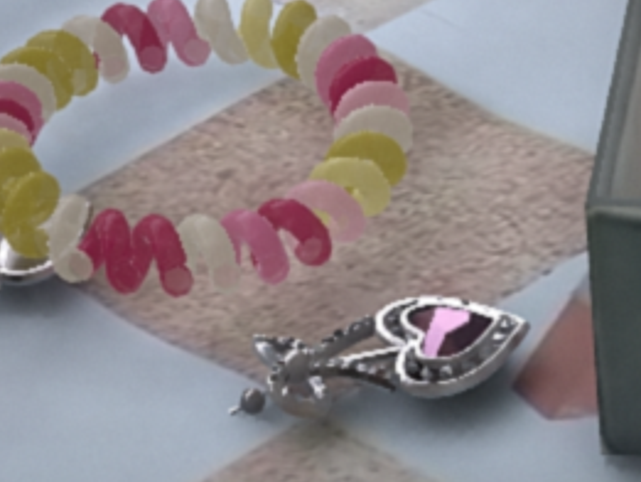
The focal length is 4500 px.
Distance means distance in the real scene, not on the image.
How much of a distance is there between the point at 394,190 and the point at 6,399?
6.8 cm

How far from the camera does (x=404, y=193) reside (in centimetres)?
62.2

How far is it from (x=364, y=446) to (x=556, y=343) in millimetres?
32

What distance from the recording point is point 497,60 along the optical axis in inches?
25.60

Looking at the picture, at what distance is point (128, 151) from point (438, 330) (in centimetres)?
7.5

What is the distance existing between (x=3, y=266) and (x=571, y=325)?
7.7cm

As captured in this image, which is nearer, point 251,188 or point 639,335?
point 639,335

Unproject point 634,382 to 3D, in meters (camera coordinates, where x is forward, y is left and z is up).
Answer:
(0.558, -0.039, -0.018)

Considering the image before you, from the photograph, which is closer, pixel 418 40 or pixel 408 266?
pixel 408 266

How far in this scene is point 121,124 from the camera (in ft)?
2.10

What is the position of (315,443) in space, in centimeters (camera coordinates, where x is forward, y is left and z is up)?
(57.2, 0.1, -2.6)

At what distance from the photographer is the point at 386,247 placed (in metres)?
0.61

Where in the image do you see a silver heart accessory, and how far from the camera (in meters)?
(433, 367), 0.575 meters

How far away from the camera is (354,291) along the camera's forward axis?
60.2 cm

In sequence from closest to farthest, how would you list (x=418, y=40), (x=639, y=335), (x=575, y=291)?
(x=639, y=335), (x=575, y=291), (x=418, y=40)

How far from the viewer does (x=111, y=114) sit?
2.113 ft

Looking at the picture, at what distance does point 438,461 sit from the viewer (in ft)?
1.86

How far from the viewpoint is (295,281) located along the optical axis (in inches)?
23.88

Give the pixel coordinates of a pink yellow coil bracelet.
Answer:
(342, 84)
